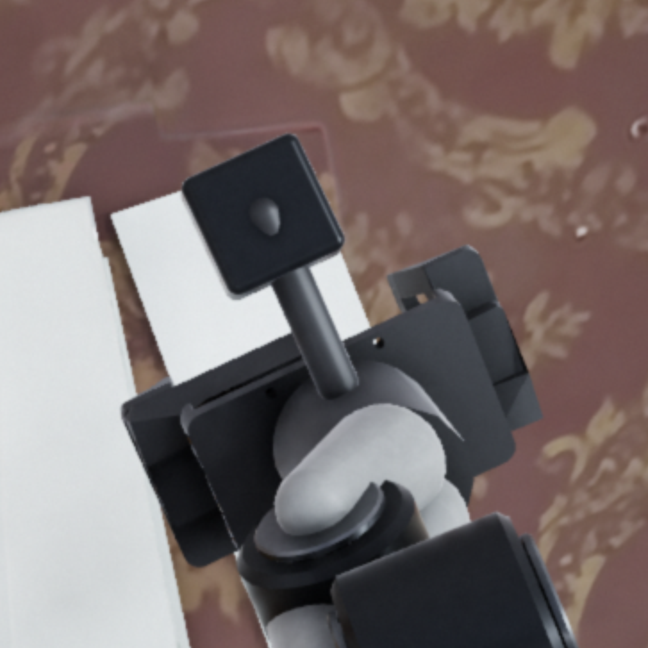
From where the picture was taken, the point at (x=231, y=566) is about 1.18 m away.
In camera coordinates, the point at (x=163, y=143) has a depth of 1.26 m.
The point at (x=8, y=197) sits 1.25 m from the camera.
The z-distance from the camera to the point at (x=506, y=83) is 1.26 m.
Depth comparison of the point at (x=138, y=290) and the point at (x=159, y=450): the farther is the point at (x=138, y=290).
